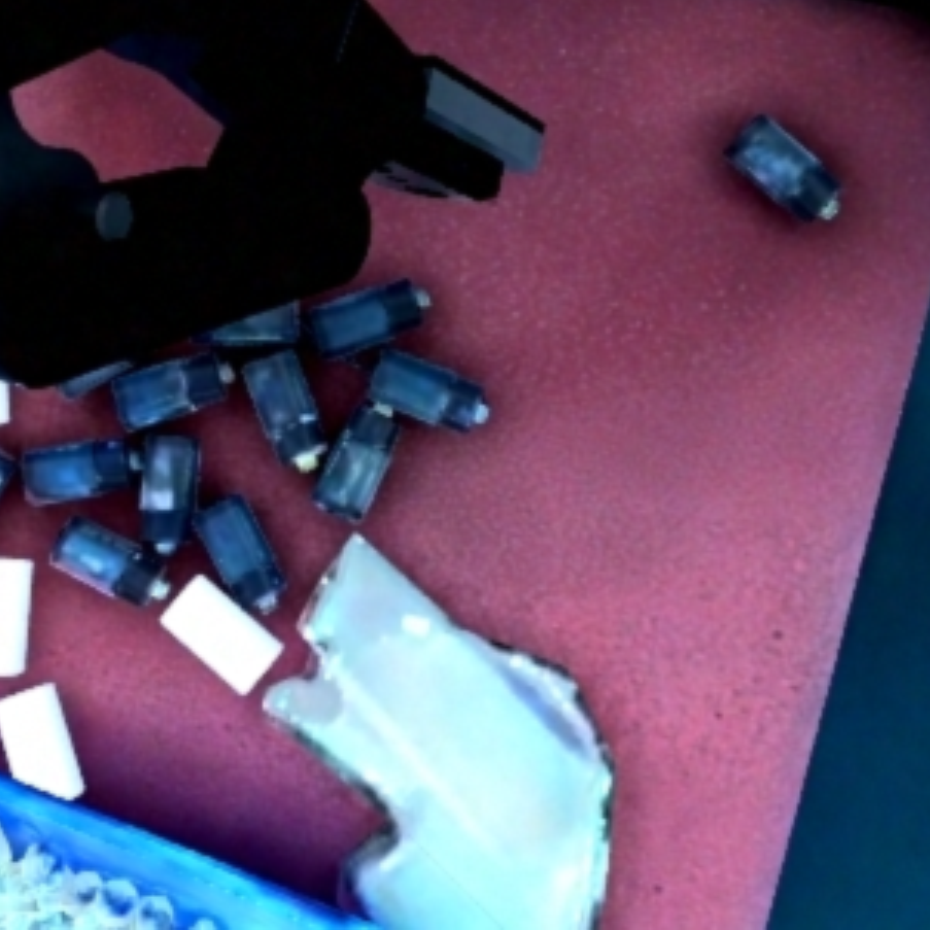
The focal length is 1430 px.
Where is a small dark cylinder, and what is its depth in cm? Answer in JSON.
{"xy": [789, 165], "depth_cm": 30.6}
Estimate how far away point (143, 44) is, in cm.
16.5
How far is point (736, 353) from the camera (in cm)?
31.3
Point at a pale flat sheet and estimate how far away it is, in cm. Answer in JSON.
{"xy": [449, 696], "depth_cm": 30.8}
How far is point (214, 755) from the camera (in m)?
0.32
